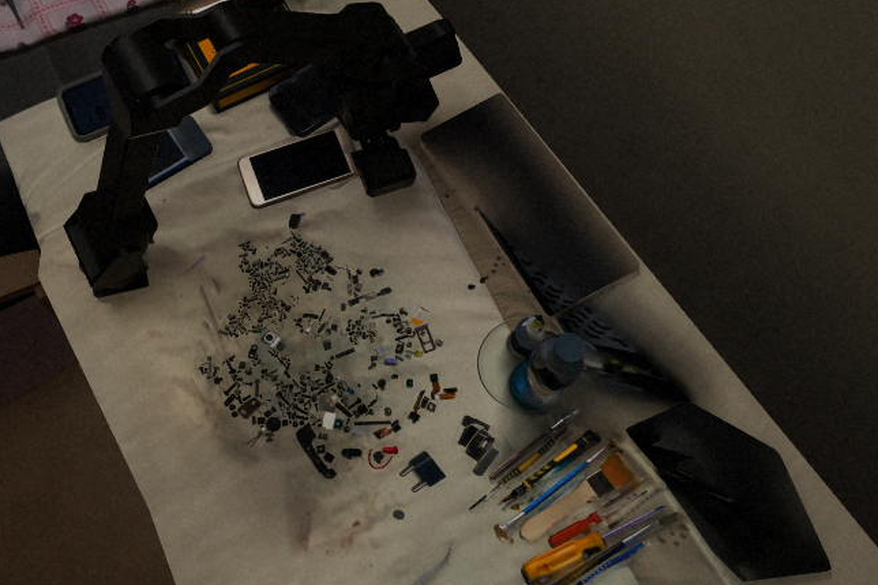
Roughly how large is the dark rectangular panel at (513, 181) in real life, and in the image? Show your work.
Real span ≈ 28.8 cm
Opposite edges: (463, 112), (594, 293)
Span in the image = sqrt((594 - 463)^2 + (293 - 112)^2) = 223 px
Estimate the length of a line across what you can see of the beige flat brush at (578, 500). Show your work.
Real span ≈ 14.4 cm
Opposite edges: (526, 539), (627, 464)
Span in the image = sqrt((627 - 526)^2 + (539 - 464)^2) = 126 px
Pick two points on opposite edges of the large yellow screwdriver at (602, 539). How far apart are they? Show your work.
Real span ≈ 17.9 cm
Opposite edges: (523, 579), (665, 508)
Span in the image = sqrt((665 - 523)^2 + (579 - 508)^2) = 159 px
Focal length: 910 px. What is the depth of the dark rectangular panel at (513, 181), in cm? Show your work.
Depth = focal length * real span / span in the image = 910 * 28.8 / 223 = 117.5 cm
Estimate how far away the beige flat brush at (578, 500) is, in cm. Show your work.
Depth = focal length * real span / span in the image = 910 * 14.4 / 126 = 104.0 cm
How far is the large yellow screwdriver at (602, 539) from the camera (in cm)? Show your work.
Depth = focal length * real span / span in the image = 910 * 17.9 / 159 = 102.4 cm
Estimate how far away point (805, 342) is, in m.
1.24
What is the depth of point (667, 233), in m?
1.40
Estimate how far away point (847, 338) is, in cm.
115.4
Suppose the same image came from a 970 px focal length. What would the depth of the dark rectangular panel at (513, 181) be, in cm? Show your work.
Depth = focal length * real span / span in the image = 970 * 28.8 / 223 = 125.3 cm
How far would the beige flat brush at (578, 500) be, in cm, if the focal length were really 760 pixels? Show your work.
Depth = focal length * real span / span in the image = 760 * 14.4 / 126 = 86.9 cm
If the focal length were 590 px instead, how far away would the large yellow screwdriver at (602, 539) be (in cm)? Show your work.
Depth = focal length * real span / span in the image = 590 * 17.9 / 159 = 66.4 cm
